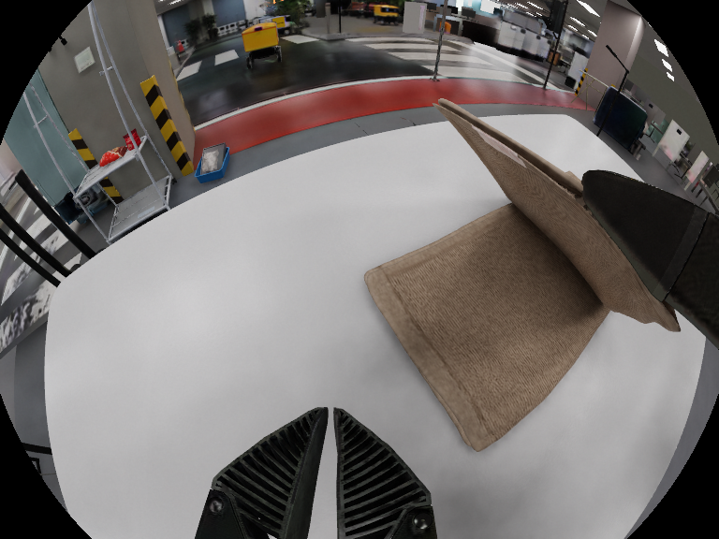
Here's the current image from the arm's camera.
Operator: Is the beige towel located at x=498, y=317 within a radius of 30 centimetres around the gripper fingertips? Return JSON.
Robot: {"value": true}
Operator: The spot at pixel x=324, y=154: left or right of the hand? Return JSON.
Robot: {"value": "left"}
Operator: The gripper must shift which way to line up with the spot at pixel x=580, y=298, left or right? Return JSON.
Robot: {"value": "right"}
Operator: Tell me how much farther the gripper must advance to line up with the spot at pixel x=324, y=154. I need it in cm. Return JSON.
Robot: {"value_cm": 26.4}
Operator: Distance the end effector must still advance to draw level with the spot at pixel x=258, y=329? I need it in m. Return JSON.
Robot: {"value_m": 0.090}
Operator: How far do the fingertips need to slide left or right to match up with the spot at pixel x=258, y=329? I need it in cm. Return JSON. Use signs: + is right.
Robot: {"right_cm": -6.5}
